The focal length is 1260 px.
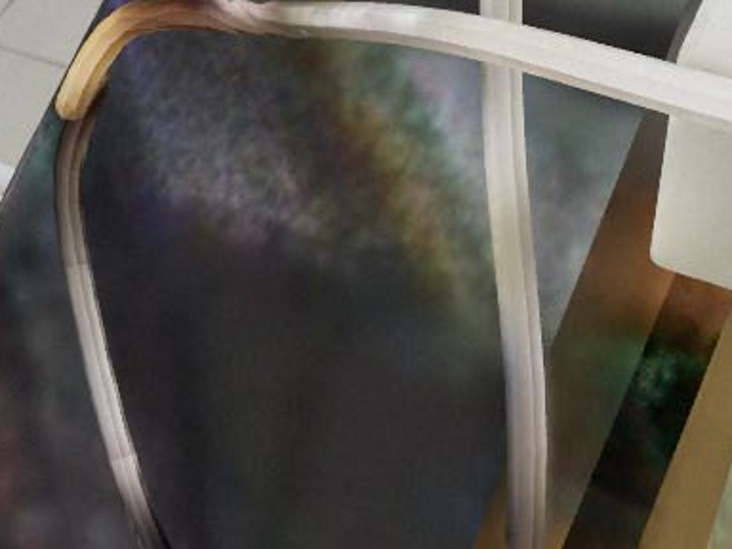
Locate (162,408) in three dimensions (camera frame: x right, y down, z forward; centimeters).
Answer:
(-4.5, 3.0, 27.8)

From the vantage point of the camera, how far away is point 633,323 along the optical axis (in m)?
0.337

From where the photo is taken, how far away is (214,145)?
0.972ft

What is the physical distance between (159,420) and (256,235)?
47mm

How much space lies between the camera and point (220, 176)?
11.54 inches

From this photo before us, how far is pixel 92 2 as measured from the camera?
6.788 feet

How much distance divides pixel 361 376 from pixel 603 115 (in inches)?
3.01

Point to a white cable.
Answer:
(679, 90)

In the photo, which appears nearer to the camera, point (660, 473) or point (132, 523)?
point (132, 523)

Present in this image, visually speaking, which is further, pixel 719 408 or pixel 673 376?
pixel 673 376

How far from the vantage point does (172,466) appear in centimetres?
27.3

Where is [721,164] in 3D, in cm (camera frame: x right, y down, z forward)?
(4.3, -1.3, 15.4)

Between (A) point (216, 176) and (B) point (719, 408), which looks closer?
(A) point (216, 176)

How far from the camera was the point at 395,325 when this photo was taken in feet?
0.883

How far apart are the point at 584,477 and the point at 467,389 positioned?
94 millimetres

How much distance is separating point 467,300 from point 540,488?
45 mm

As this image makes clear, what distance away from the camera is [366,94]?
290mm

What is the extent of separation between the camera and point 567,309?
0.261 meters
